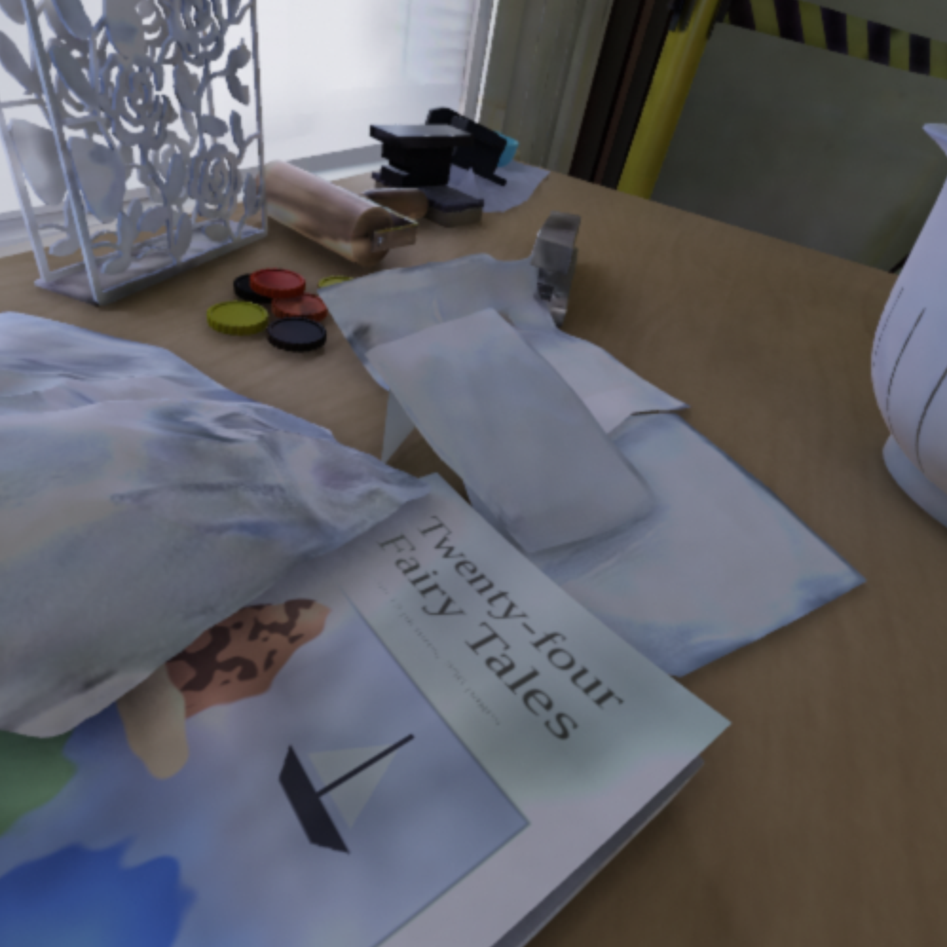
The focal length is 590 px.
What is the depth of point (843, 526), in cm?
28.6
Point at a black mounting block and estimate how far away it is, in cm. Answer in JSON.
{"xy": [422, 156], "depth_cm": 53.0}
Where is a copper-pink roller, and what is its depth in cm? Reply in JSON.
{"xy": [333, 221], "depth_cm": 40.8}
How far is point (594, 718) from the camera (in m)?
0.142
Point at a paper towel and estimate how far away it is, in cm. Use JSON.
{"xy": [482, 418], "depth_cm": 24.0}
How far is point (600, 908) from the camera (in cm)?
14.5
